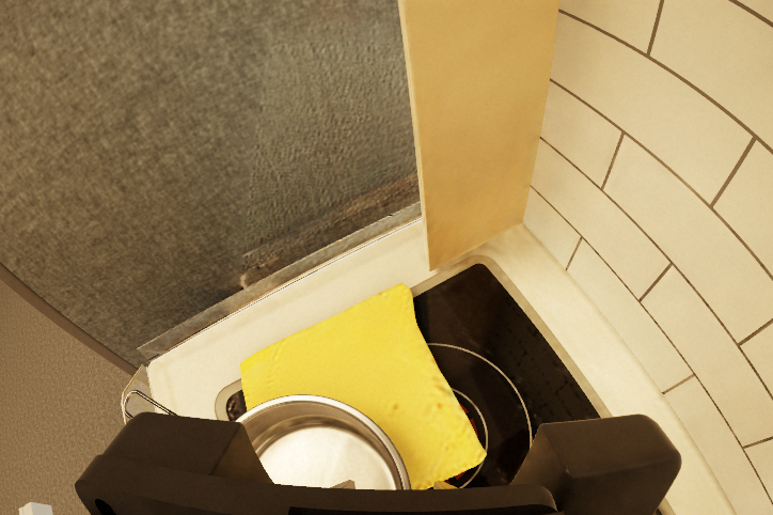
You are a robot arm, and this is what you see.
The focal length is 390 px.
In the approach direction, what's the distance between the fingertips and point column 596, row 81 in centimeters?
Approximately 5.3 cm.

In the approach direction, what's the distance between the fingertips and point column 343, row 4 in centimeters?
Approximately 21.3 cm.

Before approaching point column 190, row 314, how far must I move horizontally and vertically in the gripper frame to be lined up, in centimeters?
Left: 23.9 cm, then down: 4.4 cm.

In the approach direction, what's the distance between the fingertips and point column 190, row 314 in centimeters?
Approximately 26.6 cm.

